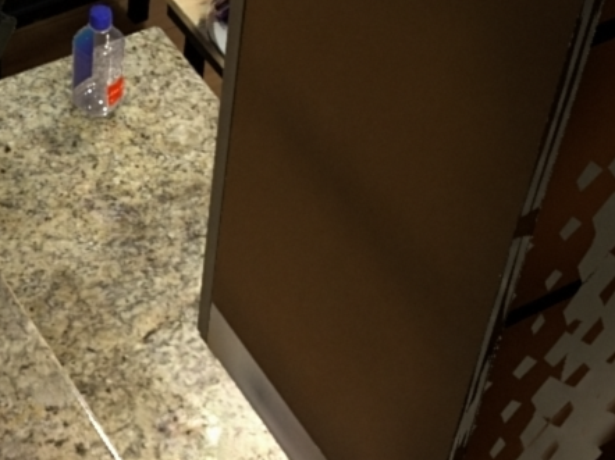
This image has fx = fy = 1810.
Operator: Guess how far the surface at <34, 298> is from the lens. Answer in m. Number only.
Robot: 2.41
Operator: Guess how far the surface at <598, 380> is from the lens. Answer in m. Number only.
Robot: 1.38
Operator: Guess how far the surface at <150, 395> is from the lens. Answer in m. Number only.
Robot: 2.33
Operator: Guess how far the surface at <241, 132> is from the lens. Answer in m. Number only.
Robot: 1.42
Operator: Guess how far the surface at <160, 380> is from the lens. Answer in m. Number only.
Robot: 2.35
